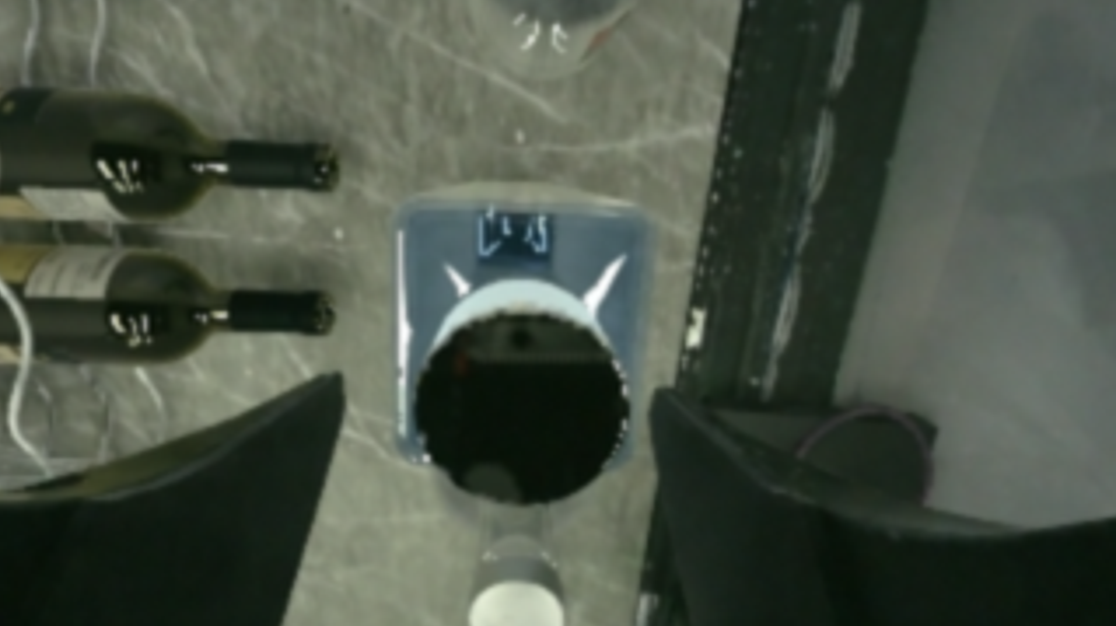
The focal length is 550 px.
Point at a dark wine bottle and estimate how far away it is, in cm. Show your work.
Pixel: (106, 173)
Endpoints: (146, 223), (152, 95)
Size in the image = sqrt((152 - 146)**2 + (223 - 95)**2) = 128 px
Real size ~ 7.2 cm
Distance = focal length * real size / size in the image = 550 * 7.2 / 128 = 30.9 cm
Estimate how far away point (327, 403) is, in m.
0.138
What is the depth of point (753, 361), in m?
0.412
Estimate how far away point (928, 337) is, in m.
0.410
